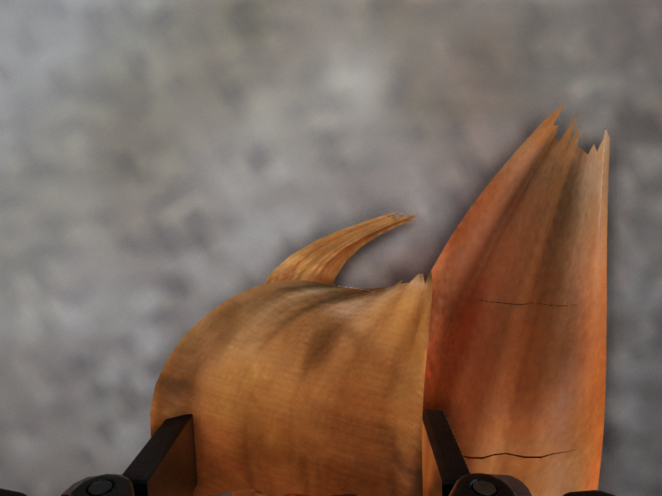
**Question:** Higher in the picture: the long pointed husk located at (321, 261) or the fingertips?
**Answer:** the long pointed husk located at (321, 261)

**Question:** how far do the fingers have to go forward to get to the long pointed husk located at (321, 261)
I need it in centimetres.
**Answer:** 2.0 cm

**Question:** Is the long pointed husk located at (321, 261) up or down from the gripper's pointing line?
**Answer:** up

